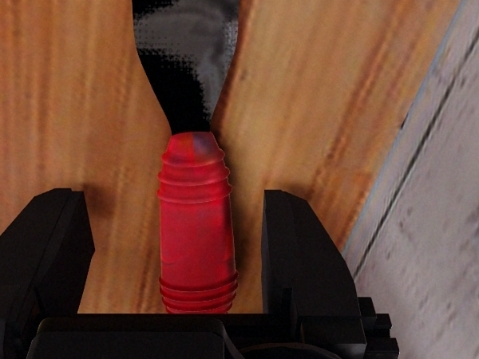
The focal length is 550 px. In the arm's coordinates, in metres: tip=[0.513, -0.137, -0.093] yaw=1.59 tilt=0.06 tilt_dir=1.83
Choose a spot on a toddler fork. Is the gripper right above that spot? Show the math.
Toddler fork: pixel (196, 47)
Going straight down, the gripper lands at: (174, 213)
Offset right in the picture ≈ 0.007 m
Offset up in the picture ≈ 0.047 m
Picture right, in the arm's axes = (cos(yaw), sin(yaw)) = (cos(1.59), sin(1.59)) = (-0.019, 1.000)
Picture up, in the arm's axes = (-sin(yaw), cos(yaw)) = (-1.000, -0.019)
Move = offset right * picture right + offset up * picture up = 0.007 * (-0.019, 1.000) + 0.047 * (-1.000, -0.019) = (-0.047, 0.006) m
Target = tip + move = (0.513, -0.137) + (-0.047, 0.006) = (0.466, -0.131) m
Length of the move = sqrt((-0.047)^2 + 0.006^2) = 0.047 m
Lined up (within 0.02 m)? 0.047 >= 0.02, so no
